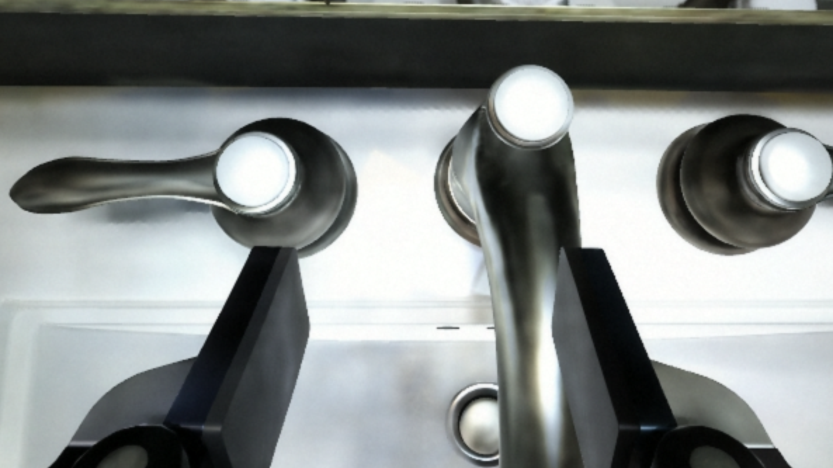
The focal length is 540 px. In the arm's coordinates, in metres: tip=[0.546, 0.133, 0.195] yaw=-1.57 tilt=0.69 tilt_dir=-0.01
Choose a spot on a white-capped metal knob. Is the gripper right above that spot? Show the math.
White-capped metal knob: at (519, 94)
Spot straight below the gripper: (434, 276)
Gap right in the picture ≈ 0.026 m
Gap up in the picture ≈ 0.054 m
Picture right, in the arm's axes = (cos(yaw), sin(yaw)) = (cos(-1.57), sin(-1.57)) = (0.001, -1.000)
Picture up, in the arm's axes = (-sin(yaw), cos(yaw)) = (1.000, 0.001)
Move = gap right × picture right + gap up × picture up = 0.026 × (0.001, -1.000) + 0.054 × (1.000, 0.001) = (0.054, -0.026) m
New position = tip + move = (0.546, 0.133) + (0.054, -0.026) = (0.600, 0.107) m
Distance to move = √(0.054² + (-0.026)²) = 0.060 m
Lined up (within 0.02 m)? 0.060 ≥ 0.02, so no
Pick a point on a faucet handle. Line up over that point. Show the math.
Faucet handle: at (238, 170)
Spot straight below the gripper: (434, 276)
Gap right in the picture ≈ -0.072 m
Gap up in the picture ≈ 0.039 m
Picture right, in the arm's axes = (cos(yaw), sin(yaw)) = (cos(-1.57), sin(-1.57)) = (0.001, -1.000)
Picture up, in the arm's axes = (-sin(yaw), cos(yaw)) = (1.000, 0.001)
Move = gap right × picture right + gap up × picture up = -0.072 × (0.001, -1.000) + 0.039 × (1.000, 0.001) = (0.039, 0.072) m
New position = tip + move = (0.546, 0.133) + (0.039, 0.072) = (0.585, 0.205) m
Distance to move = √(0.039² + 0.072²) = 0.082 m
Lined up to begin with (within 0.02 m)? 0.082 ≥ 0.02, so no
